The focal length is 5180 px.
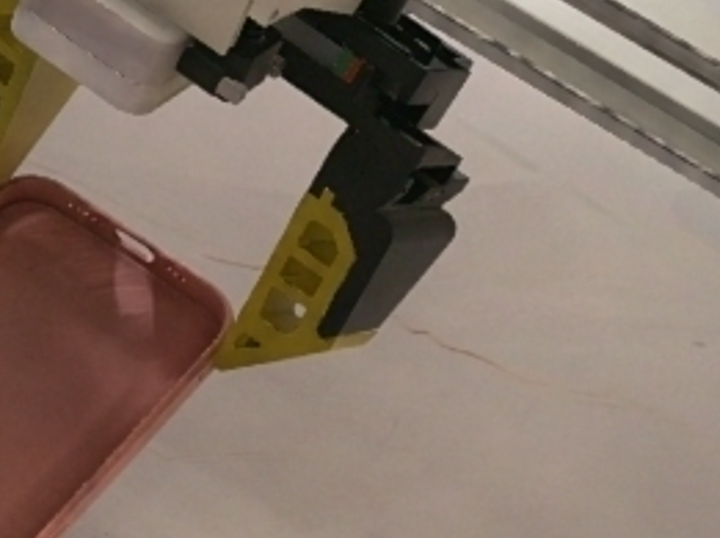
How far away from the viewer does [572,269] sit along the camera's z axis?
142.9 cm

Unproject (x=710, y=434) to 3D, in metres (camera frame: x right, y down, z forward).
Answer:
(0.094, 0.045, 1.399)

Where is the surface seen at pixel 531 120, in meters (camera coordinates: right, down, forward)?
(0.048, -0.042, 1.458)

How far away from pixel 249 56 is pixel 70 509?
0.134 meters

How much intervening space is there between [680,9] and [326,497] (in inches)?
7.71

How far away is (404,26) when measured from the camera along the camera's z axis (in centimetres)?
134.0

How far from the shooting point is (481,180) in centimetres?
144.4

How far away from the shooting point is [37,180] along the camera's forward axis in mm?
1353

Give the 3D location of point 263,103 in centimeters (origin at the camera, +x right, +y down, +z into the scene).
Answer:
(-2.7, -4.6, 145.6)

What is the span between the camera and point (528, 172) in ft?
4.747

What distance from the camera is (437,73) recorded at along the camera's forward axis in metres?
1.290

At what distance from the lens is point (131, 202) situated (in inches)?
56.42

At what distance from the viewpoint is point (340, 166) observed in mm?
1287

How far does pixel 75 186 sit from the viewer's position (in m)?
1.435
